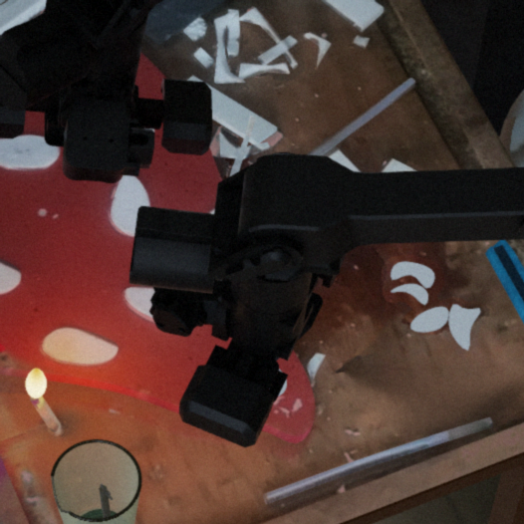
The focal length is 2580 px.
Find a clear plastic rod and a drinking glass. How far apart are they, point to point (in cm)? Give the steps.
Clear plastic rod: pixel (444, 435), depth ≈ 202.7 cm
Drinking glass: pixel (83, 520), depth ≈ 186.1 cm
Difference across the image ≈ 27.4 cm
Depth difference = 202.7 - 186.1 = 16.6 cm
Distance = sqrt(difference across the image^2 + depth difference^2) = sqrt(27.4^2 + 16.6^2) = 32.0 cm
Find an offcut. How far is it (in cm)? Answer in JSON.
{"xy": [460, 322], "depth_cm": 208.5}
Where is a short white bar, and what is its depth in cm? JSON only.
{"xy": [221, 104], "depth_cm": 217.3}
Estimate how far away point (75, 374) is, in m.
2.021
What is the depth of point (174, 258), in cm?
182.8
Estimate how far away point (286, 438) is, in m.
2.020
